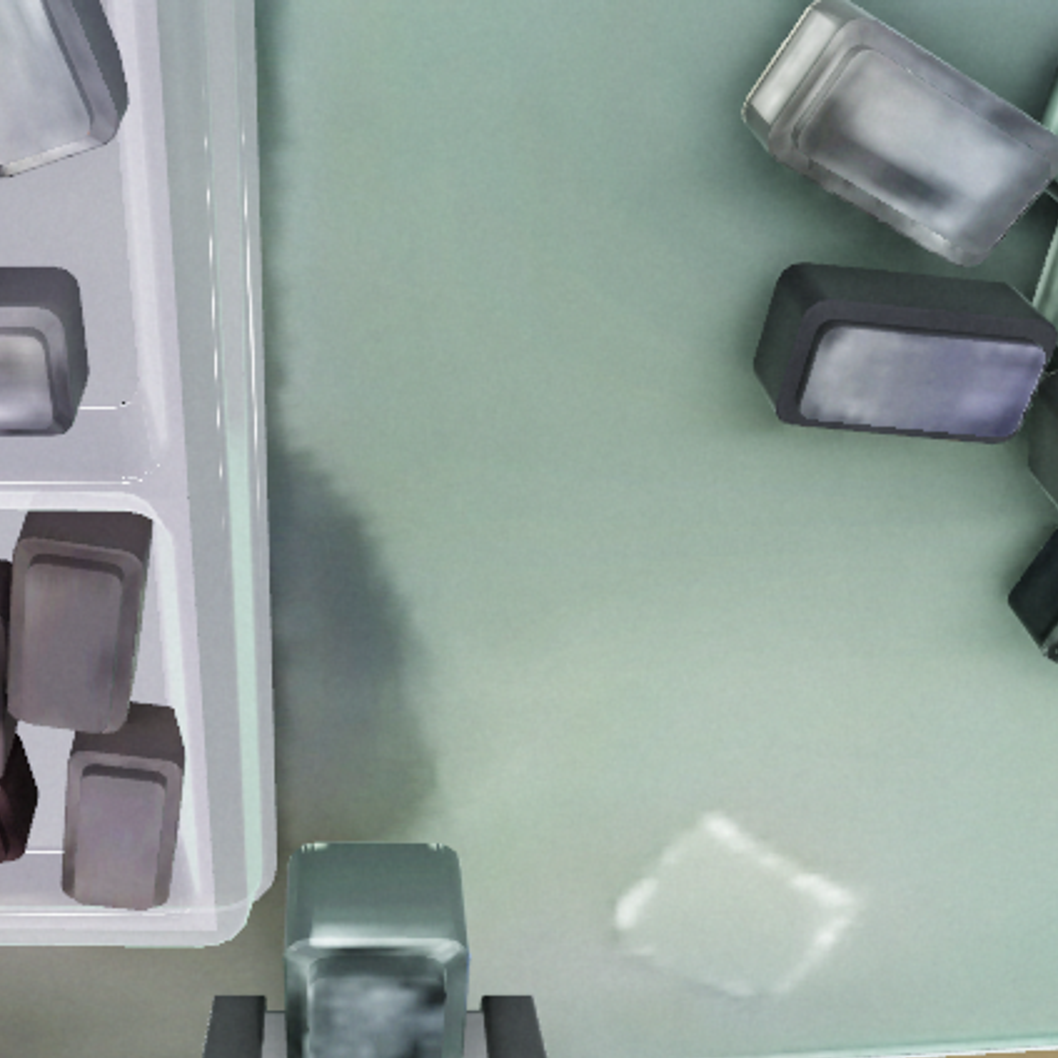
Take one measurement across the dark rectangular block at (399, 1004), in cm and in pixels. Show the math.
Physical size ≈ 1.4 cm
Edge pixels: (285, 1004), (465, 1004)
Apparent size = 465 − 285 = 180 px
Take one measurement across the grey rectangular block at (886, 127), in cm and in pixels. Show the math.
Physical size ≈ 2.8 cm
Edge pixels: (776, 57), (1022, 214)
Apparent size = √((1022 − 776)² + (214 − 57)²) = 292 px
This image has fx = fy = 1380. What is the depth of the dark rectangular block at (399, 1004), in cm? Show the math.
Depth = focal length × physical size ÷ apparent size = 1380 × 1.4 ÷ 180 = 10.7 cm
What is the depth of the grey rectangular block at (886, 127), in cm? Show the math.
Depth = focal length × physical size ÷ apparent size = 1380 × 2.8 ÷ 292 = 13.2 cm
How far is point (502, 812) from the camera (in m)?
0.197
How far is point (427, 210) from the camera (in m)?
0.148
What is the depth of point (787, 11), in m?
0.136
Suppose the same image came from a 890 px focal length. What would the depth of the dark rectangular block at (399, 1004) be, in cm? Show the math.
Depth = focal length × physical size ÷ apparent size = 890 × 1.4 ÷ 180 = 6.9 cm
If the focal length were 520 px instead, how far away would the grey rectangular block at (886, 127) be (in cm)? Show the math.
Depth = focal length × physical size ÷ apparent size = 520 × 2.8 ÷ 292 = 5.0 cm
